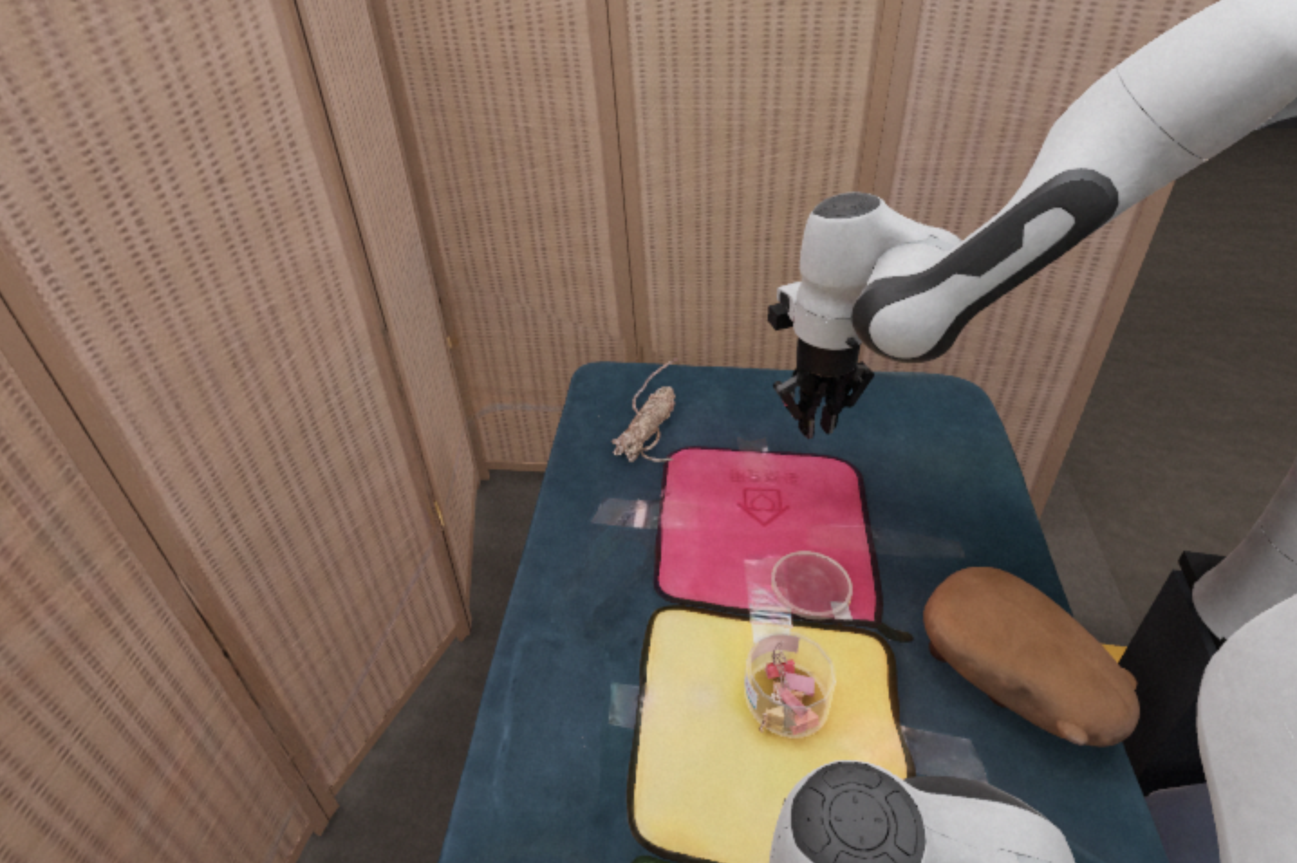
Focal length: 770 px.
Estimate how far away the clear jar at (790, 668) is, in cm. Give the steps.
True size ≈ 11.2 cm
Edges: (778, 734), (798, 632)
Size in the image = sqrt((798 - 778)^2 + (734 - 632)^2) = 104 px
Distance from the camera = focal length * true size / size in the image = 770 * 11.2 / 104 = 82.9 cm
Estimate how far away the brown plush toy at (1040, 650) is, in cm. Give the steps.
True size ≈ 12.5 cm
Edges: (999, 705), (1069, 614)
Size in the image = sqrt((1069 - 999)^2 + (705 - 614)^2) = 115 px
Distance from the camera = focal length * true size / size in the image = 770 * 12.5 / 115 = 83.7 cm
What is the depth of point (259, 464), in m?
1.19
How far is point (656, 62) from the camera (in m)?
1.49
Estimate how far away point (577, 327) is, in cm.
190.7
